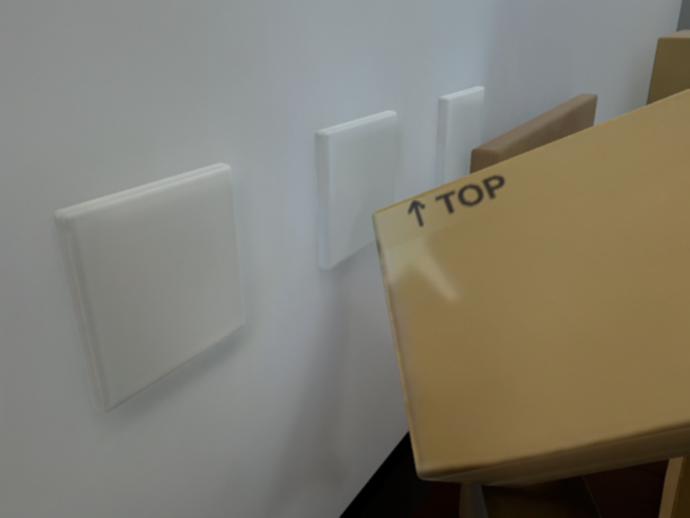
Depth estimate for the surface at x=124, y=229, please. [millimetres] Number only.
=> 230
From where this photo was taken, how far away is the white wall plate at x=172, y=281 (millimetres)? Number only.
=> 258
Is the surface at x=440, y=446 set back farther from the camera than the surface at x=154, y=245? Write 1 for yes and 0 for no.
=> 1
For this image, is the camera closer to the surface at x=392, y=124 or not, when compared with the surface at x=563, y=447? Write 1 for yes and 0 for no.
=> 0
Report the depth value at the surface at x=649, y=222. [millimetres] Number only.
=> 283
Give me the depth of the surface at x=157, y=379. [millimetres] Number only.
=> 262
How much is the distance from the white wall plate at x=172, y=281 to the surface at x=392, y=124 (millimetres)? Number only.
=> 207
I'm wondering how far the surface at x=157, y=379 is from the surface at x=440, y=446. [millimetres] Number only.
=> 140
